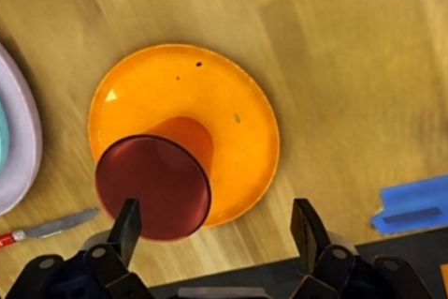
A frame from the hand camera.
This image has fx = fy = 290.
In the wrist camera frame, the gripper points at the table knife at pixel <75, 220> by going down.
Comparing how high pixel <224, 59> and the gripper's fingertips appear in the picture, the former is higher.
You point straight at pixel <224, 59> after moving 0.01 meters right and 0.07 meters up.
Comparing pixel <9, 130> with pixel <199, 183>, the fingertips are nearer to pixel <199, 183>.
